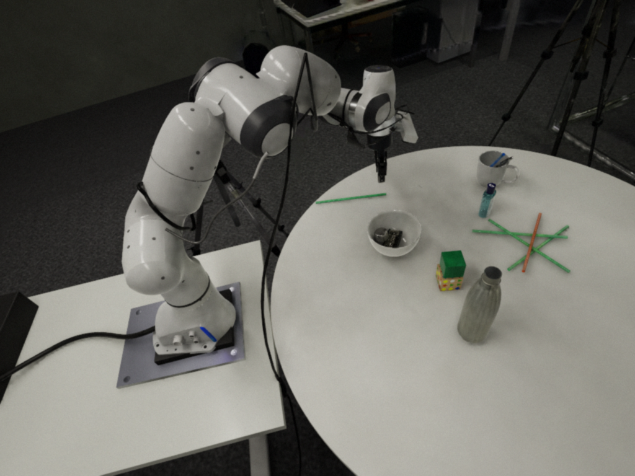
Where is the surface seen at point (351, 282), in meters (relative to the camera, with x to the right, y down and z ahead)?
(0.097, 0.127, 1.037)

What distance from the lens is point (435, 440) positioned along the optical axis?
2.445 ft

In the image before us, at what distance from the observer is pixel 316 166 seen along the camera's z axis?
2.649 meters

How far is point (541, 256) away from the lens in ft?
3.292

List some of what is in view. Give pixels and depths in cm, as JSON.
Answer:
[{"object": "patterned cube", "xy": [457, 283], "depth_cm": 94.9}, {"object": "grey metal bottle", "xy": [484, 295], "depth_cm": 73.1}, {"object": "white bowl", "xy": [409, 229], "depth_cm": 109.5}]

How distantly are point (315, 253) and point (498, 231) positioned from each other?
0.546 meters

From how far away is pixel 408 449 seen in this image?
74.3 centimetres

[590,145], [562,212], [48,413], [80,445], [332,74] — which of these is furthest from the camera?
[590,145]

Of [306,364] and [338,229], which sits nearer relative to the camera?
[306,364]

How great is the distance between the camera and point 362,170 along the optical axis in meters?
1.371

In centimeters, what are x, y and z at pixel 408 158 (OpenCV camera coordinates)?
(34.6, -30.3, 137.9)

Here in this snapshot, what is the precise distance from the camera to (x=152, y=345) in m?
0.980

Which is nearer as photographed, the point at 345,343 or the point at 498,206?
the point at 345,343

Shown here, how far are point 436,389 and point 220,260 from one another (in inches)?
28.80

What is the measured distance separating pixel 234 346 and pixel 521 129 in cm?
258.4

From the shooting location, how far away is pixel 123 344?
101.0cm

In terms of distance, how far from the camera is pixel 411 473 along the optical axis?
714 mm

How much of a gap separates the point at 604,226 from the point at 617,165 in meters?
1.538
